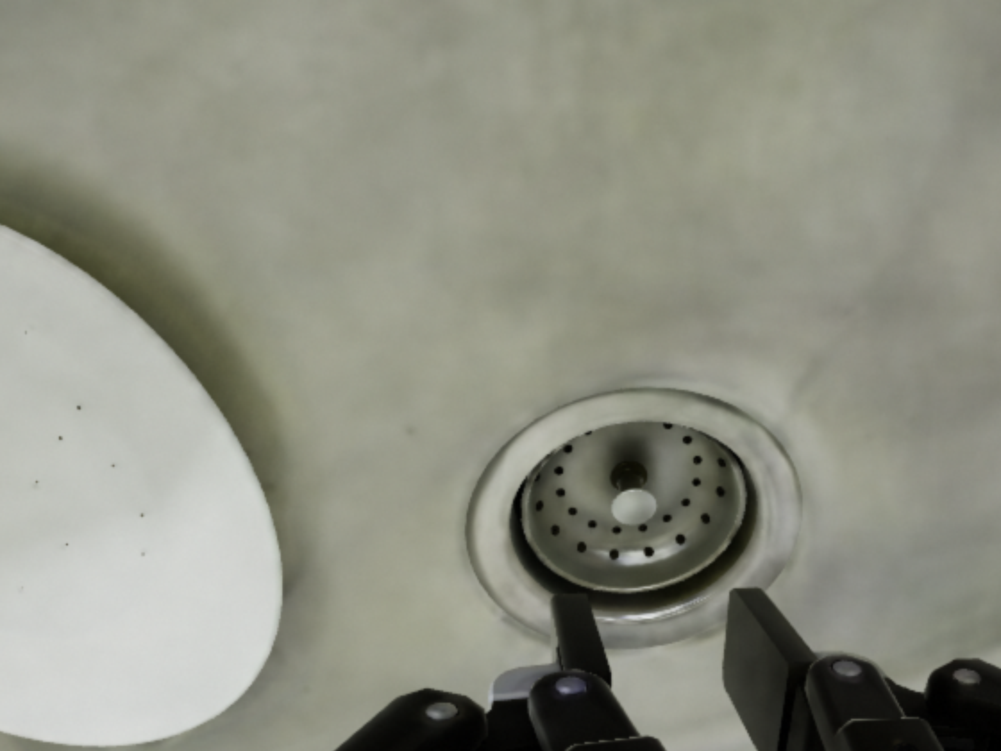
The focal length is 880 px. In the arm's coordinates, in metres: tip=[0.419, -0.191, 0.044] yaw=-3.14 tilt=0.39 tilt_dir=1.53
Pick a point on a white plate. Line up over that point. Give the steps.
White plate: at (49, 483)
Where the gripper would land: (608, 370)
Gap right in the picture ≈ -0.183 m
Gap up in the picture ≈ -0.034 m
Picture right, in the arm's axes = (cos(yaw), sin(yaw)) = (cos(-3.14), sin(-3.14)) = (-1.000, -0.002)
Picture up, in the arm's axes = (-sin(yaw), cos(yaw)) = (0.002, -1.000)
Move = gap right × picture right + gap up × picture up = -0.183 × (-1.000, -0.002) + (-0.034) × (0.002, -1.000) = (0.183, 0.034) m
Goal = tip + move = (0.419, -0.191) + (0.183, 0.034) = (0.602, -0.157) m
Distance to move = √(0.183² + 0.034²) = 0.186 m
Lined up already (within 0.02 m)? 0.186 ≥ 0.02, so no
